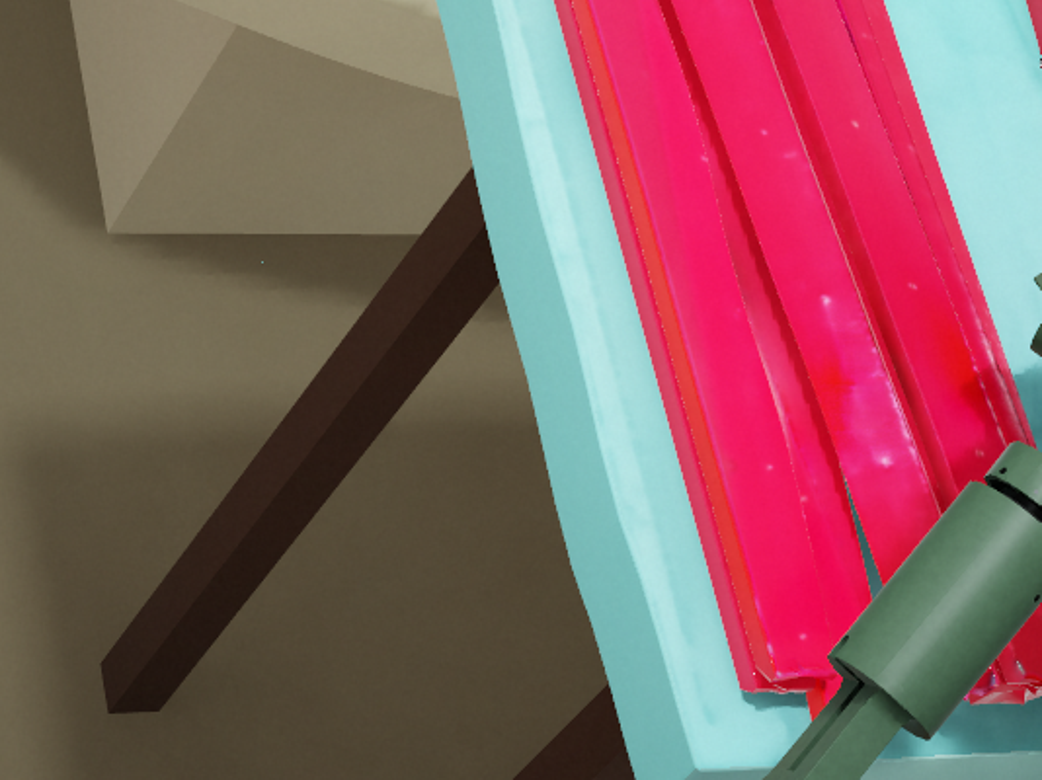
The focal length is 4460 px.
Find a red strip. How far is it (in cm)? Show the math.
Position in the image: (906, 496)
Opposite edges: (768, 270), (840, 244)
Apparent size = sqrt((840 - 768)**2 + (270 - 244)**2) = 77 px
Real size ~ 4.2 cm
Distance from the camera = focal length * real size / apparent size = 4460 * 4.2 / 77 = 243.3 cm
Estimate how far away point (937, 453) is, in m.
2.378
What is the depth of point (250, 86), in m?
3.335
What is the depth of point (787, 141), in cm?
244.6
